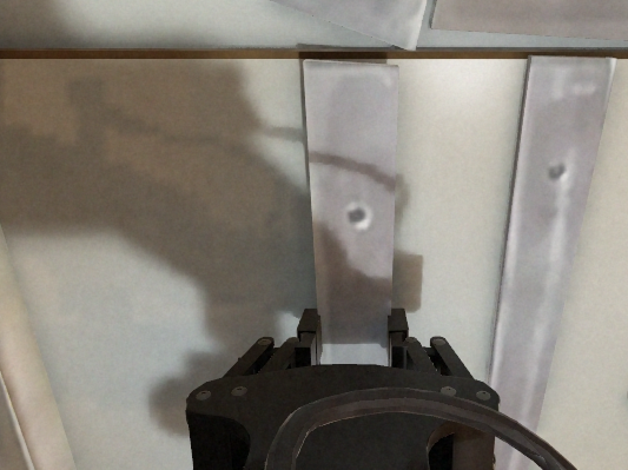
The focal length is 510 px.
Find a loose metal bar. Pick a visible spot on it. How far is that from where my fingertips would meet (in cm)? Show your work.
Where the fingertips would meet: pixel (354, 330), depth ≈ 21.0 cm
Loose metal bar: pixel (517, 361), depth ≈ 23.5 cm
Forward = object depth - fingertip depth = 23.5 - 21.0 = 2.5 cm
Right of the fingertips ≈ 7.5 cm
Down from the fingertips ≈ 1.9 cm
Distance = √(forward² + right² + down²) = √(2.5² + 7.5² + 1.9²) = 8.1 cm
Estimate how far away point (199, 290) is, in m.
0.226
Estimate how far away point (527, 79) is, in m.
0.185
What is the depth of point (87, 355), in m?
0.240
